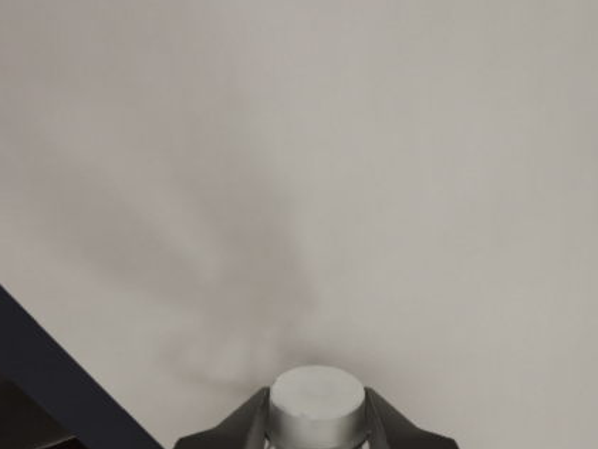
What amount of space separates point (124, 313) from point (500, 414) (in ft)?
0.437

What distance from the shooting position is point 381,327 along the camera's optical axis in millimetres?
134

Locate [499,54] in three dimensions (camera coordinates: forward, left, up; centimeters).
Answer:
(9.8, -4.5, 3.8)

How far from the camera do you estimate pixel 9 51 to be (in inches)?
3.47

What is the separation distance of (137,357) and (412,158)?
9.3cm

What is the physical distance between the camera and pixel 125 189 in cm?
10.4

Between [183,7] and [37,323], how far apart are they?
8.8cm

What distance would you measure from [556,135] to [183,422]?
0.135 m

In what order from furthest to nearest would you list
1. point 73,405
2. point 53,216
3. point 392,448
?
1. point 73,405
2. point 53,216
3. point 392,448

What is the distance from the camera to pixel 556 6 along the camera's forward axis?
3.70 inches

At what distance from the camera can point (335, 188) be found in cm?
11.0

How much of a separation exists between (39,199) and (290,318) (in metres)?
0.069

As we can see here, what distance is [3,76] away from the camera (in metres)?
0.090

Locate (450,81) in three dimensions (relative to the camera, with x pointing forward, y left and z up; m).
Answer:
(0.100, -0.035, 0.033)

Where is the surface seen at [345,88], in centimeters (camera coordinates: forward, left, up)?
(9.8, -1.0, 3.0)

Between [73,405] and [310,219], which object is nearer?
[310,219]

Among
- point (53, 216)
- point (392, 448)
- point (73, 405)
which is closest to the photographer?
point (392, 448)

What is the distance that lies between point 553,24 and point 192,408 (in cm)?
14.2

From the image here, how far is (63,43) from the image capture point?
88 mm

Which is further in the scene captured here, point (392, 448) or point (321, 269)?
point (321, 269)

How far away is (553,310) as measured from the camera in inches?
5.45

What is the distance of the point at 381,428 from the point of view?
3.23 inches

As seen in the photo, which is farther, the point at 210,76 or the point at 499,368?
the point at 499,368
